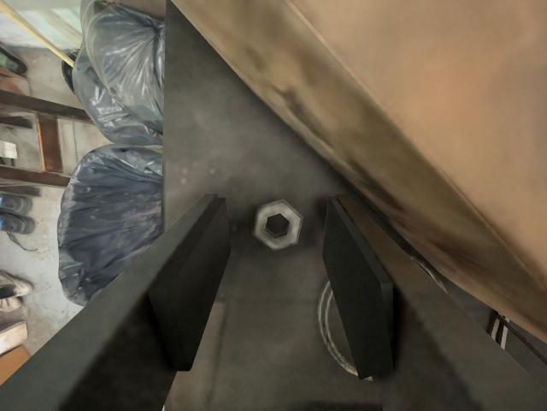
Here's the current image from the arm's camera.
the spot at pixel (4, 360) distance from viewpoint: 40.6 inches
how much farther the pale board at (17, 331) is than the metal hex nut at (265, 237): 38.6 inches
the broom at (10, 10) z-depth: 22.3 inches
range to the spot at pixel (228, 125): 3.3 inches
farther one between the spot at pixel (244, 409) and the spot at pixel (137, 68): the spot at pixel (137, 68)
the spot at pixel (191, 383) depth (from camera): 3.7 inches
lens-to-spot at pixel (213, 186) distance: 3.4 inches
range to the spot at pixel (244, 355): 3.7 inches
